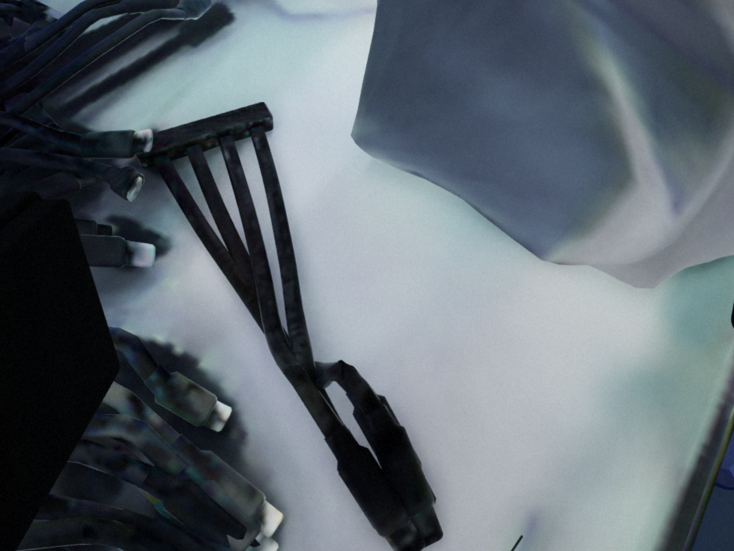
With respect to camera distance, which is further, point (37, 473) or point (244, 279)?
point (244, 279)

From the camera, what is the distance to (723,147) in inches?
5.56

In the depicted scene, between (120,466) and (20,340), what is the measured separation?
0.115 m

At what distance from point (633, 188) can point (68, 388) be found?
14.2 centimetres

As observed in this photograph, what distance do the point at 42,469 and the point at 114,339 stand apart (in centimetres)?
12.2

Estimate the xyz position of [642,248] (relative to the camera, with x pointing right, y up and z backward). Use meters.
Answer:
(0.073, 0.007, -0.176)

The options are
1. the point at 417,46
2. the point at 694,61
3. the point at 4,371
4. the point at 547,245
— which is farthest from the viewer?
the point at 547,245

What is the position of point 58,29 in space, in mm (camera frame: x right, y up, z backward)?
(-118, 94, -257)

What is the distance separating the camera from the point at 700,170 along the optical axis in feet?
0.484

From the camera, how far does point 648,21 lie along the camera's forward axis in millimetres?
135

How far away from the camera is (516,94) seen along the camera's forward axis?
0.170 metres

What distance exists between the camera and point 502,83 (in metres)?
0.171

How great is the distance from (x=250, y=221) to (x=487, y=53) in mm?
102

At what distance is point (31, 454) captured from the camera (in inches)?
2.44

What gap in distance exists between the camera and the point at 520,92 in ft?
0.555

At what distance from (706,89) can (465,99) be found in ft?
0.208

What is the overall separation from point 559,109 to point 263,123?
126 mm

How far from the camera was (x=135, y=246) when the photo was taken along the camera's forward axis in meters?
0.207

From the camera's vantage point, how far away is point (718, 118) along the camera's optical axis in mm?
137

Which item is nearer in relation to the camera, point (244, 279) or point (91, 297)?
point (91, 297)

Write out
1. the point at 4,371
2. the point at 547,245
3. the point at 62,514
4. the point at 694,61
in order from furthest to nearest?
the point at 547,245, the point at 62,514, the point at 694,61, the point at 4,371

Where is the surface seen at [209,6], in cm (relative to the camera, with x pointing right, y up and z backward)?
(-6.4, 10.9, -27.2)

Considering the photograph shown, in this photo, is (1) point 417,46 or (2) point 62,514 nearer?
(2) point 62,514
